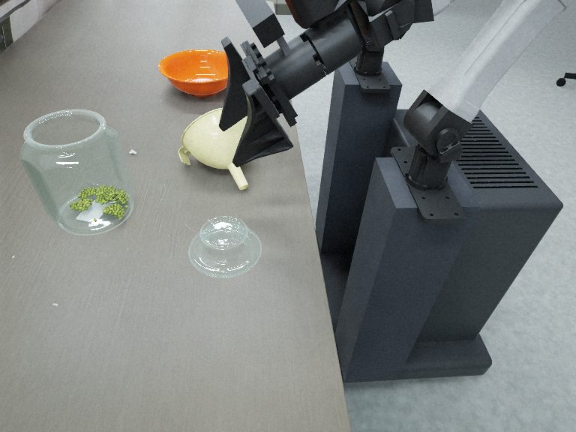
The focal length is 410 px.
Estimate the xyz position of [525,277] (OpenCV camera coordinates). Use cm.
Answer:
(88.5, 23.1, 151.6)

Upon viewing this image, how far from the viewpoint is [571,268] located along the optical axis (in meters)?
1.560

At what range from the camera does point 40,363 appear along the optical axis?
0.427m

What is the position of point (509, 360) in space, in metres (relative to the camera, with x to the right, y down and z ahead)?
(0.689, 0.449, 1.265)

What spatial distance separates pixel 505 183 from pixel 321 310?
1.902 feet

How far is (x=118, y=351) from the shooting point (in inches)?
17.34

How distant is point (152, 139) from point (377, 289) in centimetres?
50.8

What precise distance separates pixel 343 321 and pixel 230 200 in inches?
21.44

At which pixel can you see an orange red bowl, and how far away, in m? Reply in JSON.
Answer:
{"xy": [196, 74], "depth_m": 0.931}

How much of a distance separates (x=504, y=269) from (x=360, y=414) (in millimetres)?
552

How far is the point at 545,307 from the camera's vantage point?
142.1cm

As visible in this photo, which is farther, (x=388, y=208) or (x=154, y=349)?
(x=388, y=208)

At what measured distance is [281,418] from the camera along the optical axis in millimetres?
396

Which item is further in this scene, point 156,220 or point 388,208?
point 388,208

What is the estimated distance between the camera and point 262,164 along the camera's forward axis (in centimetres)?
70.7

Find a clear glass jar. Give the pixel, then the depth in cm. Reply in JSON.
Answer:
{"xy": [79, 152], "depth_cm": 48.9}

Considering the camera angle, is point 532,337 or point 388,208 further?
point 532,337

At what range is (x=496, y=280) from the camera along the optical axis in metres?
0.962

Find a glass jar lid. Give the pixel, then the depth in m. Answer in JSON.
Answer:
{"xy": [220, 249], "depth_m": 0.493}

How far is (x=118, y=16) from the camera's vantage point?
49.16 inches
